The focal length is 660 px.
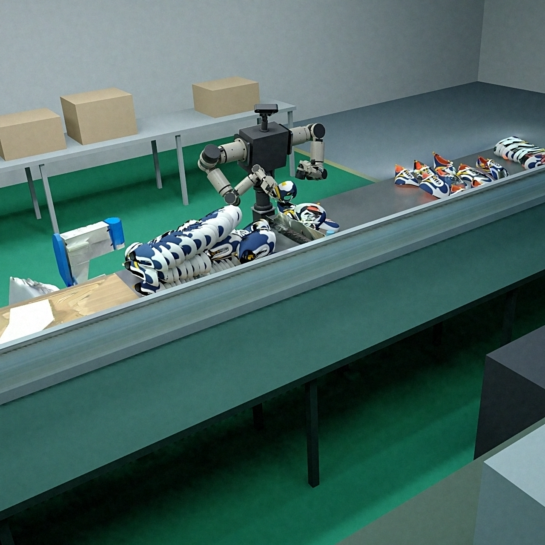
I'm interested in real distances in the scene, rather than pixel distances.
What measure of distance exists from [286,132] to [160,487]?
2387 mm

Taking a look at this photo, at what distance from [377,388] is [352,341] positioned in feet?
3.116

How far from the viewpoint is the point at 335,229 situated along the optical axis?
13.332 ft

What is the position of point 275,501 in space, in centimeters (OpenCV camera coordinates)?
(1.6, 111.9, 322.2)

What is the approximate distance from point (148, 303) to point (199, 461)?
96.5 cm

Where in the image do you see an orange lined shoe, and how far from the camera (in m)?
(431,181), 4.522 m

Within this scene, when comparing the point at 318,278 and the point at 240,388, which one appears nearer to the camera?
the point at 240,388

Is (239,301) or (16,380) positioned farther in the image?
(239,301)

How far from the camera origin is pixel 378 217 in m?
4.289

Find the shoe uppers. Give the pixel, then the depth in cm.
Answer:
(252, 249), 341.8 cm

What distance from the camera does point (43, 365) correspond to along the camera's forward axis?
290.5cm

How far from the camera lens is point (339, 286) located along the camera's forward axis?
11.862ft

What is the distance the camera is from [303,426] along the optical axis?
3695 mm

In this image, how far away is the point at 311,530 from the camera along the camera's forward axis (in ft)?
10.027

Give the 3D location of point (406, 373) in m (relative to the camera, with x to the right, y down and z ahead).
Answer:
(0.829, 0.623, 4.085)

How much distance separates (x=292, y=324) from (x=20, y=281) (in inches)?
73.53

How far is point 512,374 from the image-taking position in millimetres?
2813

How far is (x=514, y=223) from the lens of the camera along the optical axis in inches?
166.60
